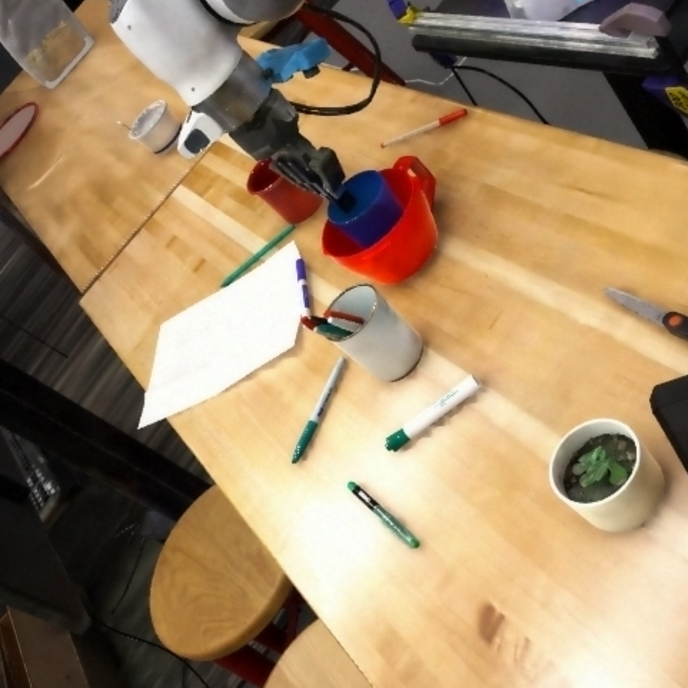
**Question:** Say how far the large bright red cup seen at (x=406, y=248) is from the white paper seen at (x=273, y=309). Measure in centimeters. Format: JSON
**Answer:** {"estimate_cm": 27}

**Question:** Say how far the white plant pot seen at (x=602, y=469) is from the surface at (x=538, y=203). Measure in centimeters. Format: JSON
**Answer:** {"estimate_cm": 41}

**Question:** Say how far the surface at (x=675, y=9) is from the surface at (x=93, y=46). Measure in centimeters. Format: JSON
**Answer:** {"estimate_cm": 185}

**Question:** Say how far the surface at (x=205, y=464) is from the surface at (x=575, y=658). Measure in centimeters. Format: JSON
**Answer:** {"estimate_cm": 59}

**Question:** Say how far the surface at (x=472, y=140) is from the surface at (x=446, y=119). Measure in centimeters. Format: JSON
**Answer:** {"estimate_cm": 7}

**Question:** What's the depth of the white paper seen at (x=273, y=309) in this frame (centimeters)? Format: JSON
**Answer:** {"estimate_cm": 129}

